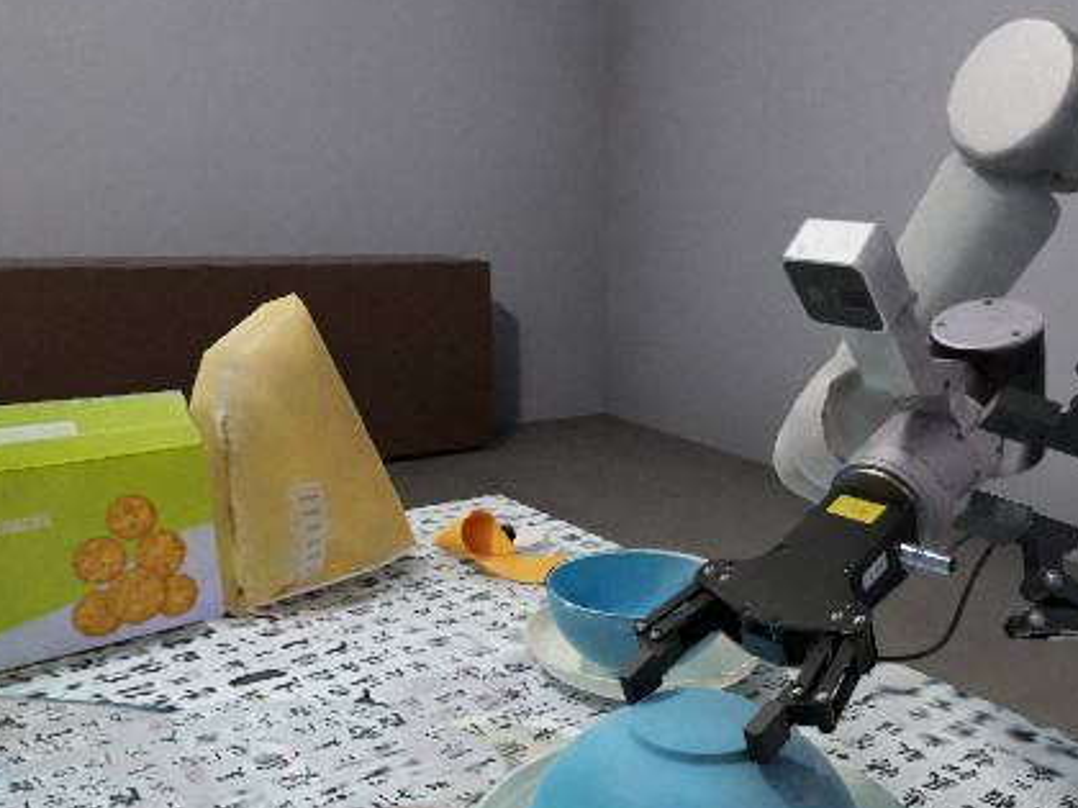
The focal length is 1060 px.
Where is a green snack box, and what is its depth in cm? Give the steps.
Location: (106, 555)
Opposite edges: (29, 403), (91, 648)
Apparent size = √((91 - 29)² + (648 - 403)²) = 253 px
Physical size ≈ 19.7 cm
Depth = focal length · physical size / apparent size = 1060 · 19.7 / 253 = 82.5 cm
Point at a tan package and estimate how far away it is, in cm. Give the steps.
Location: (316, 527)
Opposite edges: (221, 339), (326, 584)
Apparent size = √((326 - 221)² + (584 - 339)²) = 267 px
Physical size ≈ 23.3 cm
Depth = focal length · physical size / apparent size = 1060 · 23.3 / 267 = 92.5 cm
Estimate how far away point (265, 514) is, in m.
0.912
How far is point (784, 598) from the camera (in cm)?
45.8
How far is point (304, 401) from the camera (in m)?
0.914
